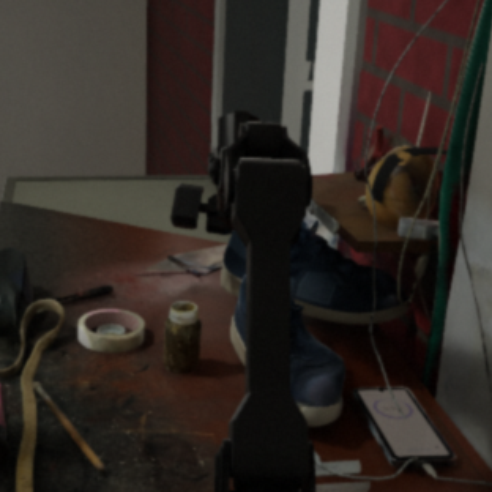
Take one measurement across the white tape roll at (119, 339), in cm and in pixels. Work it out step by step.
Actual size ≈ 9.1 cm
Edges: (79, 331), (145, 331)
Apparent size = 145 - 79 = 66 px
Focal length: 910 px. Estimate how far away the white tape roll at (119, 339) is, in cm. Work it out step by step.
Depth = focal length * actual size / apparent size = 910 * 9.1 / 66 = 125.5 cm
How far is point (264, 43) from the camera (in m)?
2.115
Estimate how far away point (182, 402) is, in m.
1.135
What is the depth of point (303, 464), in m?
0.810
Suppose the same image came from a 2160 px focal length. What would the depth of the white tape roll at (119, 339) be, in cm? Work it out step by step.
Depth = focal length * actual size / apparent size = 2160 * 9.1 / 66 = 297.8 cm
